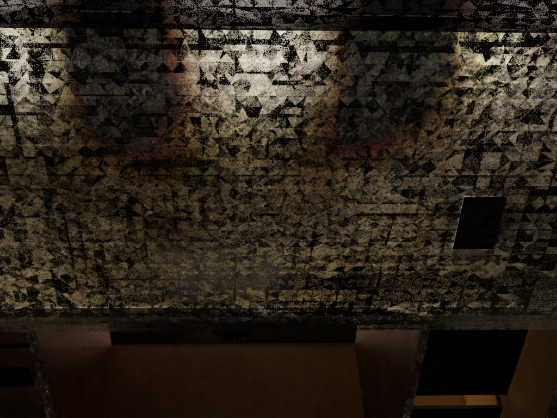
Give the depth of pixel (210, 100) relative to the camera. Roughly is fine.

4 feet

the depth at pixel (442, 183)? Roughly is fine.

4 feet

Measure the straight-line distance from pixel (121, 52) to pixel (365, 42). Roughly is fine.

1 foot

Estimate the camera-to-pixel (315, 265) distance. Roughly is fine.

5 feet

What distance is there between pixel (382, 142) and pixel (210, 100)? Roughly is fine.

1 foot

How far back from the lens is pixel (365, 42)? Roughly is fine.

4 feet

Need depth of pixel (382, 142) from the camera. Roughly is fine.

4 feet

